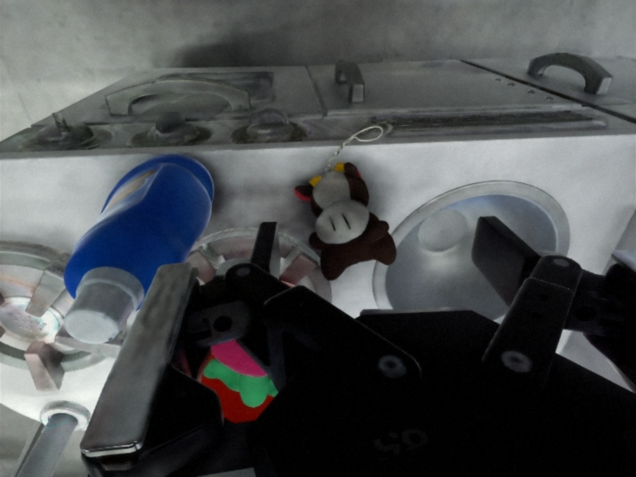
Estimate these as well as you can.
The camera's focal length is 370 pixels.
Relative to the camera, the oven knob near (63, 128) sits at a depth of 0.259 m.
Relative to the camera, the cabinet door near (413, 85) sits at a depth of 0.421 m.
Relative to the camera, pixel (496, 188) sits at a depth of 0.268 m.
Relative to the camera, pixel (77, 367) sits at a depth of 0.319 m.
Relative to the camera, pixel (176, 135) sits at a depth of 0.266 m.
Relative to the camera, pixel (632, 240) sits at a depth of 0.296 m.
